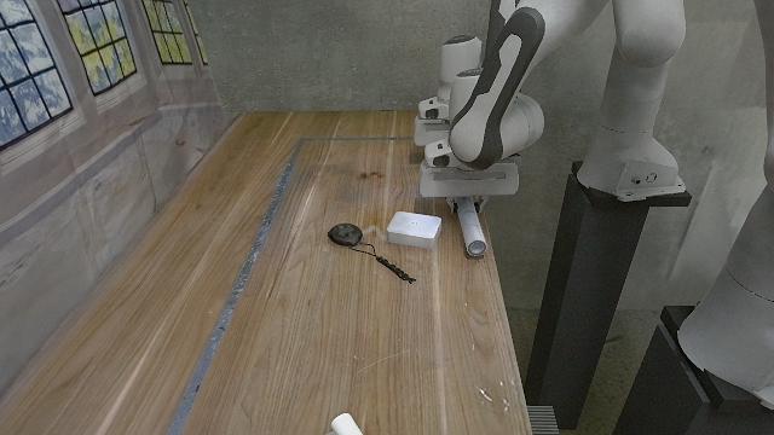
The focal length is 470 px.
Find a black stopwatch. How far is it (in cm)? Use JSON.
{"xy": [351, 231], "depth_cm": 94.5}
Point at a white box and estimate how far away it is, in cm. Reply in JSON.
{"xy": [399, 226], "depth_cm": 94.0}
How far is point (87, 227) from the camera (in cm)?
83.5
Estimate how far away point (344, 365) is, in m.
0.695
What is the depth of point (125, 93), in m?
0.927
